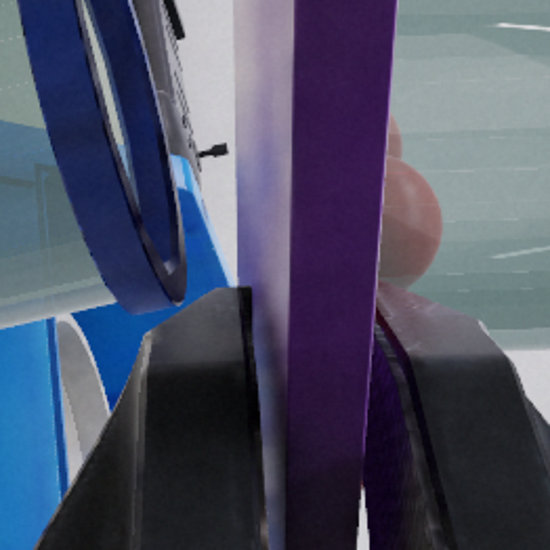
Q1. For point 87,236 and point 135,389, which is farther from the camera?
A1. Point 87,236.

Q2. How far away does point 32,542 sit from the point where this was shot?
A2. 21.2cm.

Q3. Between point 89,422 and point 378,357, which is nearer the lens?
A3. Point 378,357.

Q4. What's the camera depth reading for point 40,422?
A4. 22.6cm.

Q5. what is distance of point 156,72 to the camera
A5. 75.8cm.

